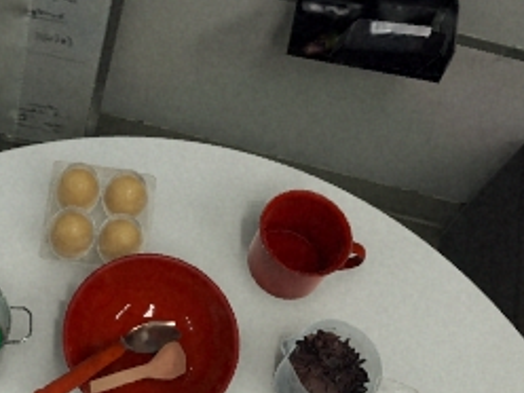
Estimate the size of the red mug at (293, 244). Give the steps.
True size ≈ 10.8 cm
Edges: (249, 270), (344, 215)
Apparent size = √((344 − 249)² + (270 − 215)²) = 110 px
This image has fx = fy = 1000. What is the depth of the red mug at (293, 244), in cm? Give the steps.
Distance from the camera = focal length × true size ÷ apparent size = 1000 × 10.8 ÷ 110 = 98.2 cm
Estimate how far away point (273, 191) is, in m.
1.05
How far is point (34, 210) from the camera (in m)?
1.00
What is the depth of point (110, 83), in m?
1.70
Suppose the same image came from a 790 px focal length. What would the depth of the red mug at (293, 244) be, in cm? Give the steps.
Distance from the camera = focal length × true size ÷ apparent size = 790 × 10.8 ÷ 110 = 77.6 cm
